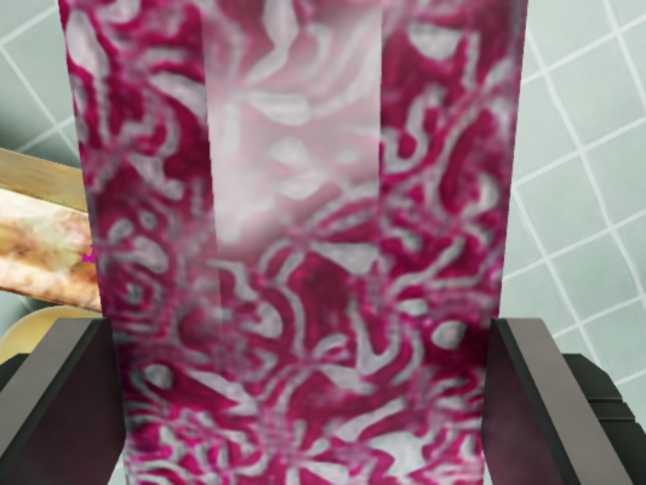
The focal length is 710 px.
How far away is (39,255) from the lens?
327 millimetres

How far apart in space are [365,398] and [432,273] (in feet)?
0.068

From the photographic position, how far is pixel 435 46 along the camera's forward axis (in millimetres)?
85

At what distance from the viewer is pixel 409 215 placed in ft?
0.302

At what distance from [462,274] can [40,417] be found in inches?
2.16

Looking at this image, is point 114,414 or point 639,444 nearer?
point 639,444

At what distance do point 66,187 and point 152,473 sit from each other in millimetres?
248

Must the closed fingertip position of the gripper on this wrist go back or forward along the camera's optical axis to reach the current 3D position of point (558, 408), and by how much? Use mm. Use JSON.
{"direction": "back", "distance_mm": 24}

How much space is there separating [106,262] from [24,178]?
0.821 ft

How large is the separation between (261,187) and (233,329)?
2.1cm

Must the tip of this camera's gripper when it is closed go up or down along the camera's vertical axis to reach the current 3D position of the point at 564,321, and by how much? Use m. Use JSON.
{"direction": "down", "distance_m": 0.025}

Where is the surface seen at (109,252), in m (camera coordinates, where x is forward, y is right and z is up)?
(0.098, -0.029, -0.001)

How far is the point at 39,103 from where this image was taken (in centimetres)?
36.2

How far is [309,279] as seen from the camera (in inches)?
3.74

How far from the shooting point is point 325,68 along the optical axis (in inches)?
3.33

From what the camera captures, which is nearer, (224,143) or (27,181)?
(224,143)

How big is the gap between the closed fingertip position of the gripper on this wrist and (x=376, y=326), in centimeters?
1.5

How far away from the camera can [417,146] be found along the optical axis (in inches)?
3.50

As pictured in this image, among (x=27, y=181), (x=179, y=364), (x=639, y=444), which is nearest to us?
(x=639, y=444)

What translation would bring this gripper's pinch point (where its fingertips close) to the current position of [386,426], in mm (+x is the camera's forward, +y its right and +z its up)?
(1, 12, -6)

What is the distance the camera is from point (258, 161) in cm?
8.9

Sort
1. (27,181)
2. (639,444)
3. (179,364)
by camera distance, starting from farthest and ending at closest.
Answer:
(27,181) > (179,364) > (639,444)

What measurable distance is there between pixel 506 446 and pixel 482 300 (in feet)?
0.065

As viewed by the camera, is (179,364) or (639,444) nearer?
(639,444)

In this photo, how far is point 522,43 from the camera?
86mm

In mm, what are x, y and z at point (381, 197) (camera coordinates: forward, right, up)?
(91, 7, 6)

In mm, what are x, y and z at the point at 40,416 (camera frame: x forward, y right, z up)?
(79, -31, -19)
